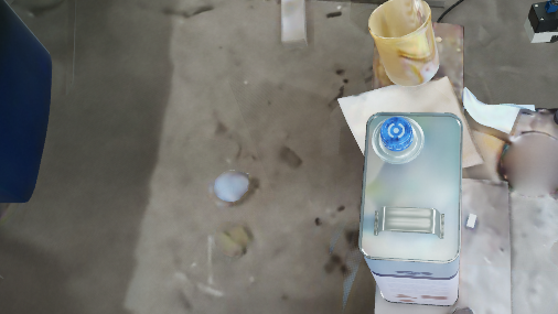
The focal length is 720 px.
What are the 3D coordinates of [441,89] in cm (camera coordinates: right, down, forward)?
(26.0, -10.7, 115.6)

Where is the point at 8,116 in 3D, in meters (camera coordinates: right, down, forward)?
(-0.814, -0.123, 2.177)

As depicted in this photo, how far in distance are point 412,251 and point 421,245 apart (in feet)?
0.041

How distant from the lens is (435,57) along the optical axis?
1.133 meters

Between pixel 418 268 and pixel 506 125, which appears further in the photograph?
pixel 506 125

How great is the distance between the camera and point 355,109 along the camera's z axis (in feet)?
3.918

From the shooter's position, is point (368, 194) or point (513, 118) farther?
point (513, 118)

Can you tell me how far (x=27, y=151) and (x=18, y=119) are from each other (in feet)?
0.345

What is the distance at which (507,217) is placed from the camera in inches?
43.02

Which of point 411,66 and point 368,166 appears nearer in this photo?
point 368,166

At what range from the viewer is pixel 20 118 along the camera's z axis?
7.354ft

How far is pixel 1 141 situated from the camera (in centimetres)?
213.4

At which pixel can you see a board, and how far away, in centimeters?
[492,249], 107.8 centimeters

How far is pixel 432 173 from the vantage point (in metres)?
0.837

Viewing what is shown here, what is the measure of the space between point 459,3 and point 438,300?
160.8 centimetres

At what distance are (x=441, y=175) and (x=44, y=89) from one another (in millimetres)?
1885

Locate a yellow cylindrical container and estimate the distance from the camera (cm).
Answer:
(408, 22), 116.2 cm

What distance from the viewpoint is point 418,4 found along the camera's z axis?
1122mm

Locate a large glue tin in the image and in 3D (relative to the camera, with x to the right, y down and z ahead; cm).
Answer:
(409, 262), at (14.7, 11.9, 81.5)

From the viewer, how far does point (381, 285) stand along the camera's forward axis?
973 mm
